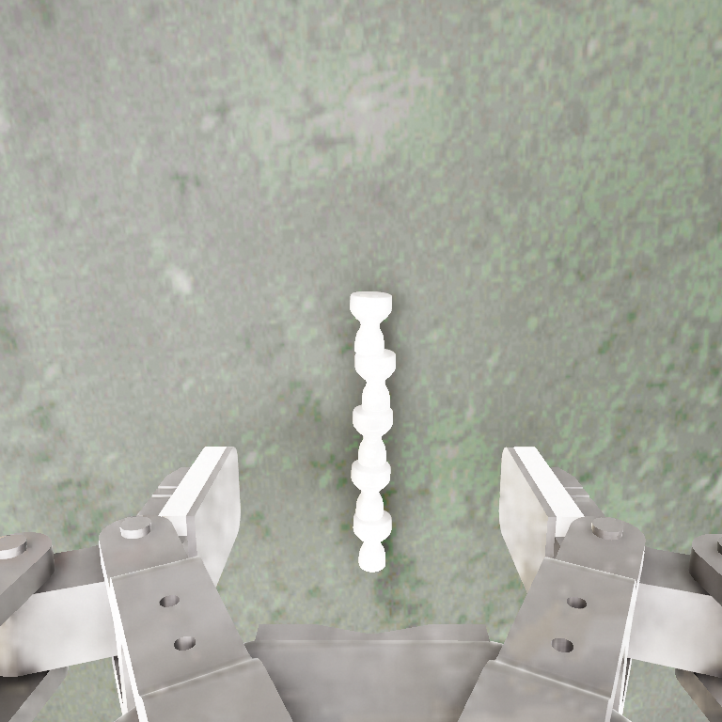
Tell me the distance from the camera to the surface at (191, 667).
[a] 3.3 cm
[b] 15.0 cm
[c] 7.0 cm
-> c
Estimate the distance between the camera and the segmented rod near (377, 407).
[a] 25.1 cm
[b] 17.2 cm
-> b
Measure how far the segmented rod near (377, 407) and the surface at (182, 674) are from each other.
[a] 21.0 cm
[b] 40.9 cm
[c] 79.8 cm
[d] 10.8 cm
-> d
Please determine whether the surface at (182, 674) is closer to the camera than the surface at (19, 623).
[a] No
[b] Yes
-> b
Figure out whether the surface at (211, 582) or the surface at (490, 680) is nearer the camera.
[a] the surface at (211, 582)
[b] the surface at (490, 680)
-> b
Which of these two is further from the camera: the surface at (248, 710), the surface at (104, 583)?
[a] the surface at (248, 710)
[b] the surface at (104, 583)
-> b
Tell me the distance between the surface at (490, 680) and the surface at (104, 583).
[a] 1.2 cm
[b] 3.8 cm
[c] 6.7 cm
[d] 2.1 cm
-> c
